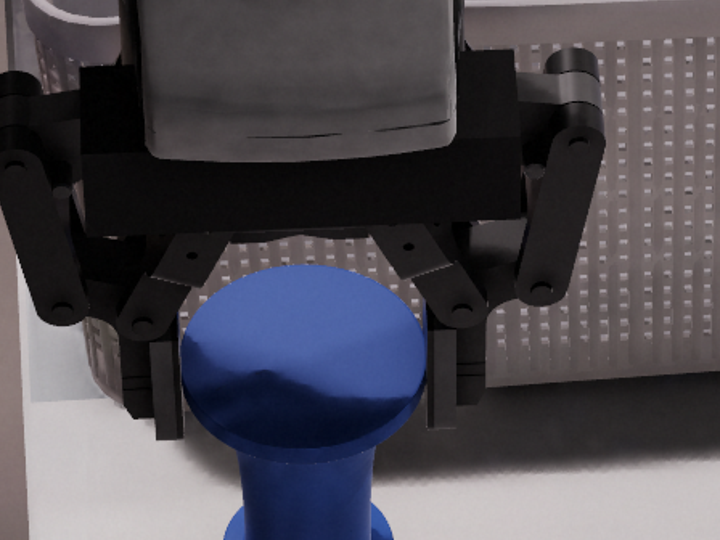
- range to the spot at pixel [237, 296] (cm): 147
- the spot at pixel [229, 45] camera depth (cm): 128
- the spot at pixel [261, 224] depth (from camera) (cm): 131
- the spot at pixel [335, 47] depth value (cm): 128
